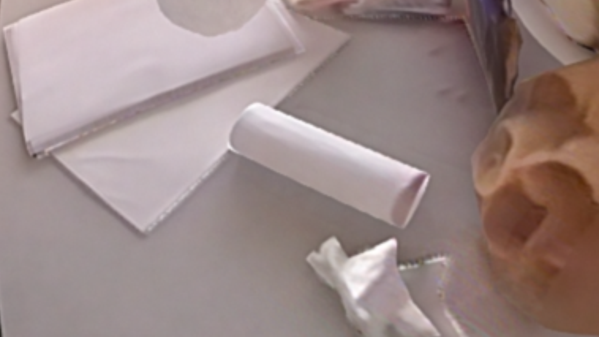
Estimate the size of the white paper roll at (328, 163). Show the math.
Real size ≈ 13.5 cm
Edges: (234, 123), (418, 202)
Apparent size = √((418 - 234)² + (202 - 123)²) = 200 px
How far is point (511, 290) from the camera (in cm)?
30.4
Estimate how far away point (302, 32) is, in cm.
48.3
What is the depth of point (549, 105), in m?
0.347
